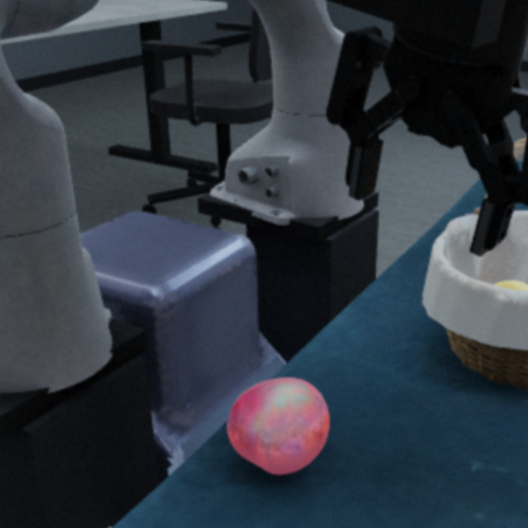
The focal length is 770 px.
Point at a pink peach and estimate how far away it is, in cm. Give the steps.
Pixel: (284, 409)
Edges: (245, 459), (316, 388)
Apparent size = sqrt((316 - 245)^2 + (459 - 388)^2) = 100 px
Actual size: about 7.6 cm
Distance = focal length * actual size / apparent size = 770 * 7.6 / 100 = 58.5 cm
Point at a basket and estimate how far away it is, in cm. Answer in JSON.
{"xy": [504, 322], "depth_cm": 65.7}
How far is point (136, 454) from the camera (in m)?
0.78
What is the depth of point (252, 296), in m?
0.98
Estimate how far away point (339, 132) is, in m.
1.02
